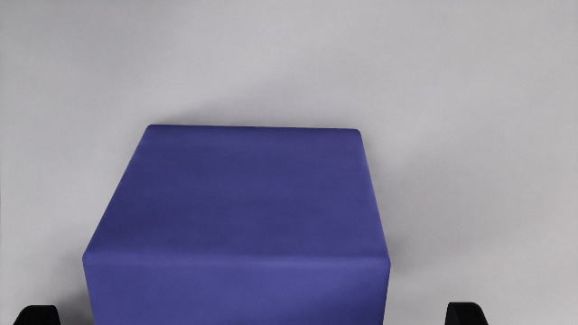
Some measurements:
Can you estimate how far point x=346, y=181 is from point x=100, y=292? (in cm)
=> 5.9 cm
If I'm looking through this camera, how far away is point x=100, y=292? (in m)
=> It's about 0.115 m away.
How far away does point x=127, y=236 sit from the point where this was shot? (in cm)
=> About 11.6 cm.
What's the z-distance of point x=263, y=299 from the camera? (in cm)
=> Depth: 11.6 cm.
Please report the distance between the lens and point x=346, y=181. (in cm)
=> It's about 13.7 cm away.
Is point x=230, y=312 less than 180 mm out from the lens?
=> yes
